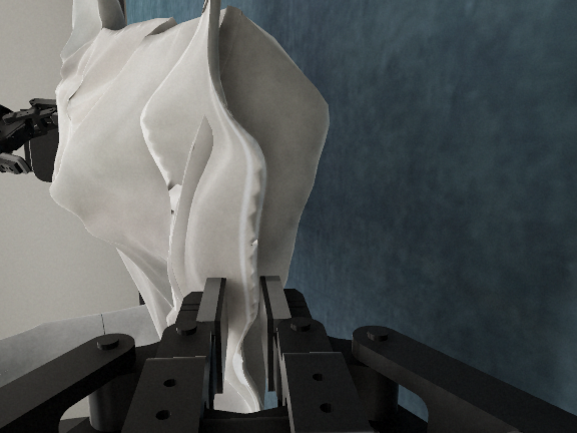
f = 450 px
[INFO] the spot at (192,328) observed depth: 4 inches.
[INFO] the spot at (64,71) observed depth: 13 inches.
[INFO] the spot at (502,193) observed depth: 8 inches.
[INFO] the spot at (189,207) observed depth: 6 inches.
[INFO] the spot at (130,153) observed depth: 7 inches.
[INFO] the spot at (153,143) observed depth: 6 inches.
